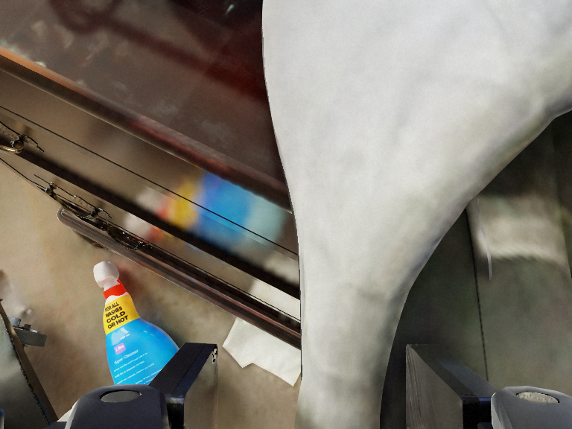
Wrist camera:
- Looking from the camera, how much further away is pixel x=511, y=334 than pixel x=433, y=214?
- That's about 1.5 inches.
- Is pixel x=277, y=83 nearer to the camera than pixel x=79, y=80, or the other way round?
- I'd say pixel x=277, y=83.
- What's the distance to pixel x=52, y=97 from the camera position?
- Its depth is about 9.5 inches.
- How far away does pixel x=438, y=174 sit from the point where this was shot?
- Depth: 3.3 inches.
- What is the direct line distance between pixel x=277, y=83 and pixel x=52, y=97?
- Looks like 6.0 inches.
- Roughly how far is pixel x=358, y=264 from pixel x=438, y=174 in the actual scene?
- Straight line: 0.9 inches.
